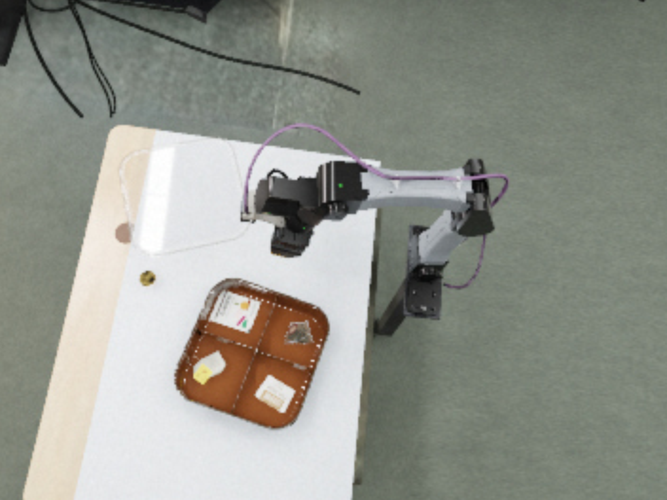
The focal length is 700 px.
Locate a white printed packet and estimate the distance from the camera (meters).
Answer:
[234, 313], 1.478 meters

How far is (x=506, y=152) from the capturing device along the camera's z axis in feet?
7.671

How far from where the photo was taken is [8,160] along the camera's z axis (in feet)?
7.183

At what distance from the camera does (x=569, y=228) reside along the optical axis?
2.265 metres

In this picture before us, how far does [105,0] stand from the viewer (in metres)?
2.391

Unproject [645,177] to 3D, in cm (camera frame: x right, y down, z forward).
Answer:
(108.6, -25.3, 235.1)

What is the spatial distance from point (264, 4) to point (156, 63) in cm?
43.3

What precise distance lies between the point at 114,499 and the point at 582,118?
1.905m

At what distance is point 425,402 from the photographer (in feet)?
6.712

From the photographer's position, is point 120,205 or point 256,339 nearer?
point 256,339

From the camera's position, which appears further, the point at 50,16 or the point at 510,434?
the point at 50,16

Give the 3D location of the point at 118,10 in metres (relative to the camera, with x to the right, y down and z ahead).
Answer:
(-0.719, -0.806, 2.392)

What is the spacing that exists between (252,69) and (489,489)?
4.992 feet

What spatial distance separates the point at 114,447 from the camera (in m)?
1.388

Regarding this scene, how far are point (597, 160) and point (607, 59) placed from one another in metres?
0.430

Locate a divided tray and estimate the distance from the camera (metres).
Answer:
(262, 339), 1.470 metres

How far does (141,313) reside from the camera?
1.475 metres

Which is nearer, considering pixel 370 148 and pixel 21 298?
pixel 21 298

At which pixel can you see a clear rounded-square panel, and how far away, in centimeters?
(175, 190), 155.9 centimeters

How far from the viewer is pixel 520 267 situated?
2205mm
